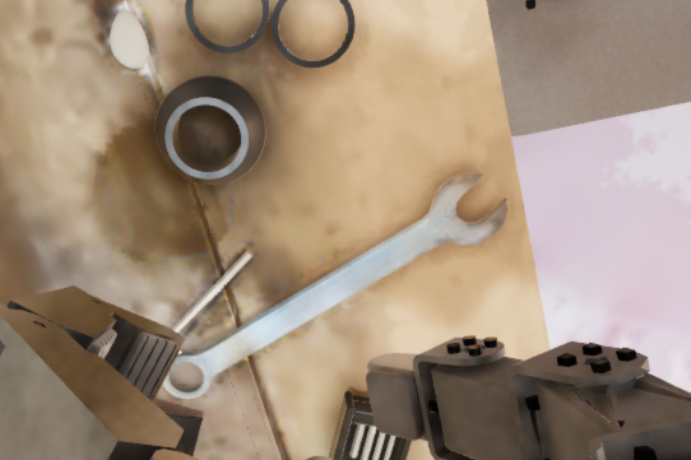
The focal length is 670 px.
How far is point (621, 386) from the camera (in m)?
0.141
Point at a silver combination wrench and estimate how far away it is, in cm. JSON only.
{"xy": [327, 294], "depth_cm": 31.4}
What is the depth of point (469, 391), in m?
0.175
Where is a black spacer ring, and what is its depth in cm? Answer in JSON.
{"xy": [205, 43], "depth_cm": 27.8}
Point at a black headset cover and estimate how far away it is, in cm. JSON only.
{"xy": [242, 98], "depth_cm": 28.2}
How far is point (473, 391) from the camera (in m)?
0.174
